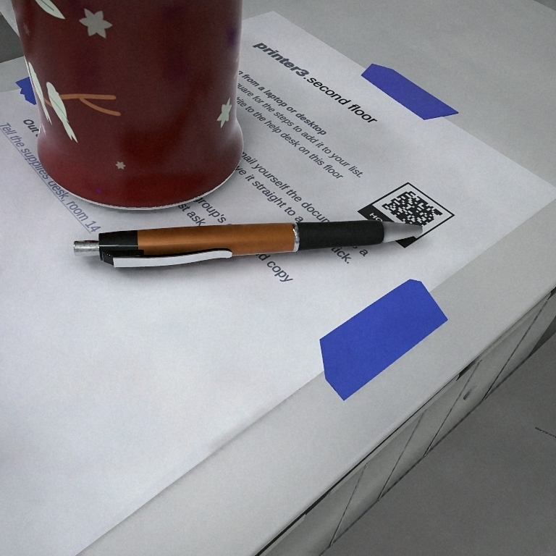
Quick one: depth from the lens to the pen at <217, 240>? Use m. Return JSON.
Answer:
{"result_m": 0.239}
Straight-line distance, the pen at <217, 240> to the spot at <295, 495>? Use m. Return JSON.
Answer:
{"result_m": 0.099}
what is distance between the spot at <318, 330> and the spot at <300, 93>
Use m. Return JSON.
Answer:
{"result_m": 0.158}
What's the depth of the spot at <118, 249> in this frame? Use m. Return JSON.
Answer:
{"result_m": 0.232}
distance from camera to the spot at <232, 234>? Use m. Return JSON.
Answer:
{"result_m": 0.241}
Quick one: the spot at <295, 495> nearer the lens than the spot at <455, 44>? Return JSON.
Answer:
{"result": true}
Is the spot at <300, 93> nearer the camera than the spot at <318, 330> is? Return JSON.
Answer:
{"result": false}
